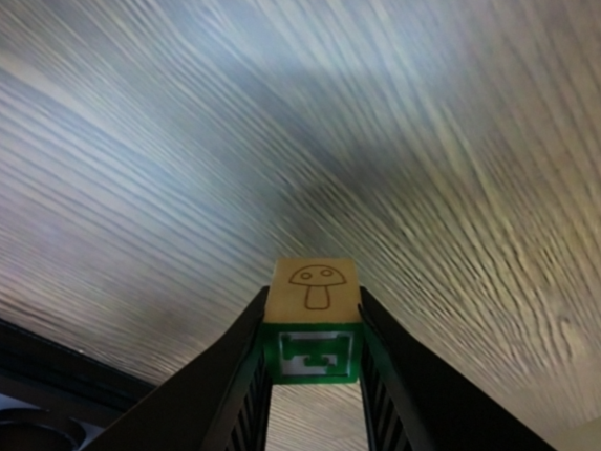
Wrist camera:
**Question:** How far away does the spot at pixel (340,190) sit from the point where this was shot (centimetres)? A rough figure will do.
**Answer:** about 18 cm

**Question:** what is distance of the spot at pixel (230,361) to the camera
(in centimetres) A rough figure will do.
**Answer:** about 5 cm

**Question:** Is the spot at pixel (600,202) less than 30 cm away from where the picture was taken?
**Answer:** yes

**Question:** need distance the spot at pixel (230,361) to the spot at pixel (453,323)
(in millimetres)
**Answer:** about 264 mm

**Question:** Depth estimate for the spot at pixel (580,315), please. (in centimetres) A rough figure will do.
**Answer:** about 23 cm

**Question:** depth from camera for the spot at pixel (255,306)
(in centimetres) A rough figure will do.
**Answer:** about 8 cm

